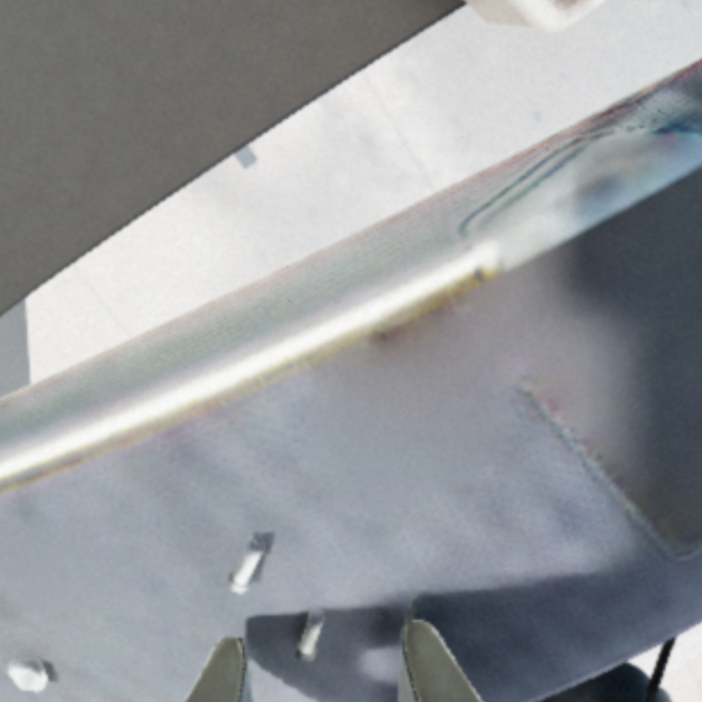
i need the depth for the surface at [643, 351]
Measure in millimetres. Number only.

85

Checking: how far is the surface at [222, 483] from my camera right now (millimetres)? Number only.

88

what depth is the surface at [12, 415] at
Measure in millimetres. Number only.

100

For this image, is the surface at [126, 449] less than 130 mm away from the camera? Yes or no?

yes

